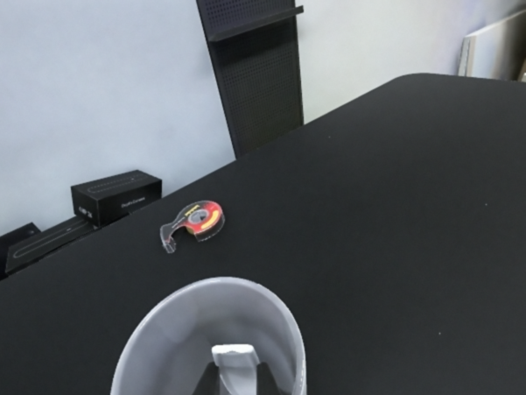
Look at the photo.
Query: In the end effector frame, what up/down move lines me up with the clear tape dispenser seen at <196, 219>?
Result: Viewed through the wrist-mounted camera, the clear tape dispenser seen at <196, 219> is displaced vertically from the gripper's boresight by 1.5 cm up.
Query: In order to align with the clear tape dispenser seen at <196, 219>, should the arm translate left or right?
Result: In this image, the clear tape dispenser seen at <196, 219> sits on the gripper's left.
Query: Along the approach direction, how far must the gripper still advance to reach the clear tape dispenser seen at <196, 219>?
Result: Moving straight along its axis, the tool tip reaches the level of the clear tape dispenser seen at <196, 219> after 32.2 cm.
